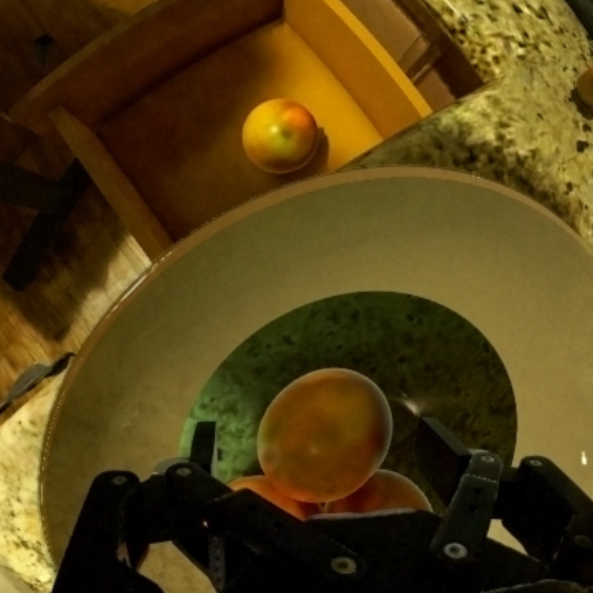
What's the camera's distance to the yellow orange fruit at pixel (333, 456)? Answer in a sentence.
The yellow orange fruit at pixel (333, 456) sits 13.9cm from the camera.
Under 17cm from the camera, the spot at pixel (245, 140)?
no
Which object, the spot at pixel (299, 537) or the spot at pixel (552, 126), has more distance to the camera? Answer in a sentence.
As for the spot at pixel (299, 537) and the spot at pixel (552, 126), the farther away is the spot at pixel (552, 126).
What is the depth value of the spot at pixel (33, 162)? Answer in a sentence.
Seen from the camera, the spot at pixel (33, 162) lies at a depth of 99.3cm.
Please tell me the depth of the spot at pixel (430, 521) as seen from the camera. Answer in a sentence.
The depth of the spot at pixel (430, 521) is 8.6cm.
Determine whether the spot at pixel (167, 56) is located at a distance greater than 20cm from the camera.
yes
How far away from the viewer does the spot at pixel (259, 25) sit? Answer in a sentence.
The depth of the spot at pixel (259, 25) is 35.7cm.
